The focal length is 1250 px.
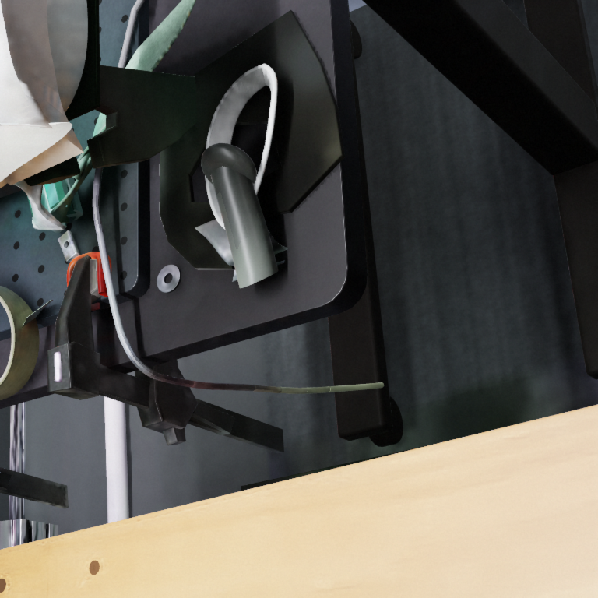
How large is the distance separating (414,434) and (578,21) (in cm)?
57.5

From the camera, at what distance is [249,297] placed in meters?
0.787

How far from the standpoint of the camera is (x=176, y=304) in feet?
2.689

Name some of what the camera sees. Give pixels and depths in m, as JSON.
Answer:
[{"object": "curved grey tube", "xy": [236, 214], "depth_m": 0.768}, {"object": "small metal bracket", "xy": [71, 247], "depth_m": 0.865}, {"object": "tape roll", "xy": [19, 314], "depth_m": 0.857}, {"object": "washer", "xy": [169, 289], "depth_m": 0.824}]

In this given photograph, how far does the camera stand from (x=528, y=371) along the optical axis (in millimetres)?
1601

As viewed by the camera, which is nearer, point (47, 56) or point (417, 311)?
point (47, 56)

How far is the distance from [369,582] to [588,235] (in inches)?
36.07

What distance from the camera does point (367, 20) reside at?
1919 mm

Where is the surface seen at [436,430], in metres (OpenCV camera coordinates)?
(0.181, 0.174, 1.650)

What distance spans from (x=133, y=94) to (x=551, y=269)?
3.063 feet

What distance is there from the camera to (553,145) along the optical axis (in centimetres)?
147.2

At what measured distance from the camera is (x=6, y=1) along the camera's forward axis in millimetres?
643

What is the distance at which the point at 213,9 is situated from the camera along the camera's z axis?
0.880 meters

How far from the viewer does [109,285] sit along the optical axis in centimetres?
82.3

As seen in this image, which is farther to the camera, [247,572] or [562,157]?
[562,157]

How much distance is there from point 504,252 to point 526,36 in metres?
0.376

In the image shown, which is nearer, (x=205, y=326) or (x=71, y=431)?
(x=205, y=326)

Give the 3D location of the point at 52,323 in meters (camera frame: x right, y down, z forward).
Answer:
(-0.173, 0.017, 0.876)
